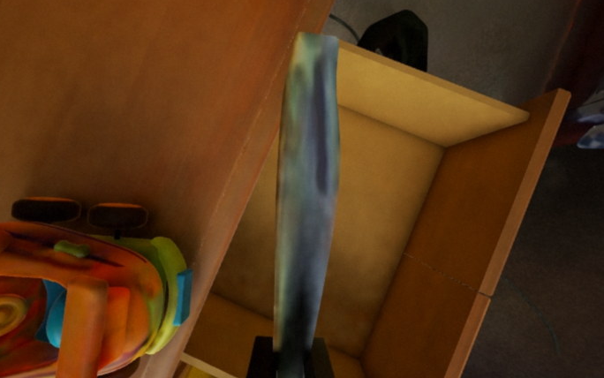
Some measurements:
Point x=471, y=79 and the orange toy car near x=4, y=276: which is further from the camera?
point x=471, y=79
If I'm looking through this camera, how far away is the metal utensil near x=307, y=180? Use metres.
0.07
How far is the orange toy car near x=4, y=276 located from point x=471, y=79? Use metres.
1.21
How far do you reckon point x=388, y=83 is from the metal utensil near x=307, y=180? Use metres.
0.21
